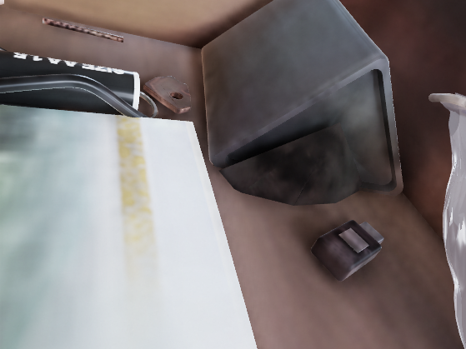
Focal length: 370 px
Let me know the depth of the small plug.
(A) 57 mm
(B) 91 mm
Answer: B
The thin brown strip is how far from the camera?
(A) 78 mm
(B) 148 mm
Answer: B
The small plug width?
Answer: 11 mm
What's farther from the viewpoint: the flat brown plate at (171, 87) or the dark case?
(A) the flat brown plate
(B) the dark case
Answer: A
